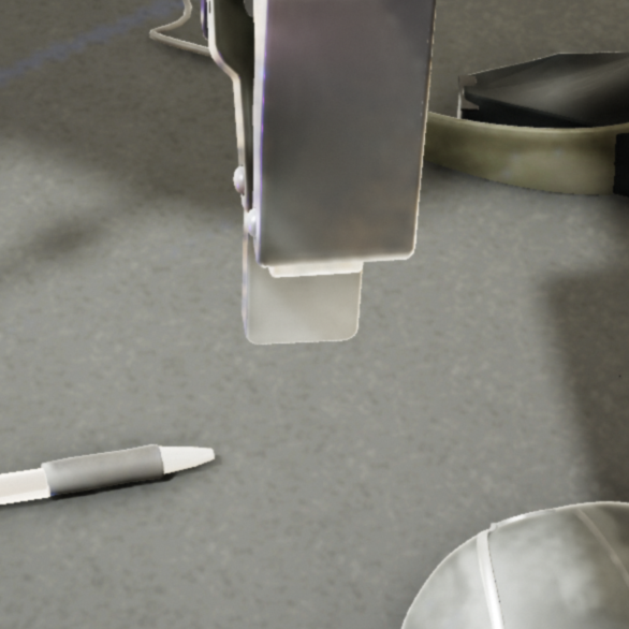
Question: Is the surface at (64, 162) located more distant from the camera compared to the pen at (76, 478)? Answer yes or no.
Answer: Yes.

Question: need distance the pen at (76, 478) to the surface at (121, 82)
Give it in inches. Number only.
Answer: 8

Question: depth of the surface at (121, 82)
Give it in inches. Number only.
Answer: 36

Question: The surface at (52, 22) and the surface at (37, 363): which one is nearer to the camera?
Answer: surface at (37, 363)

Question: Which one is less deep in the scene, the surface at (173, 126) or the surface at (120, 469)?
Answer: surface at (120, 469)

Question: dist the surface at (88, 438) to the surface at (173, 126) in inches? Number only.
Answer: 6

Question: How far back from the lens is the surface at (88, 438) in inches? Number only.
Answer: 30

